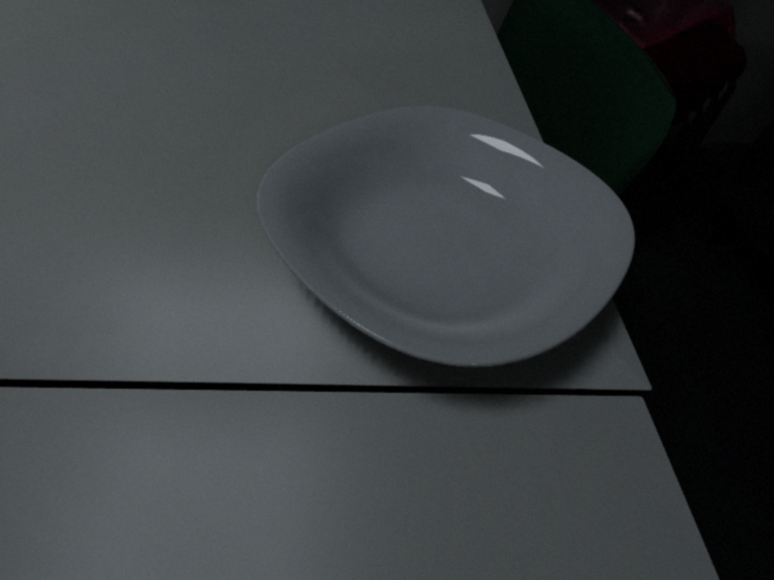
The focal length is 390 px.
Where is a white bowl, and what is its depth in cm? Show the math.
Position in the image: (387, 256)
Edge pixels: (284, 154), (600, 311)
Size in pixels = √((600 − 284)² + (311 − 154)²) = 353 px
True size ≈ 21.1 cm
Depth = focal length × true size ÷ size in pixels = 390 × 21.1 ÷ 353 = 23.3 cm
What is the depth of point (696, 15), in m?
0.844
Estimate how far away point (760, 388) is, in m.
1.040
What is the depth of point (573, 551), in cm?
16.7
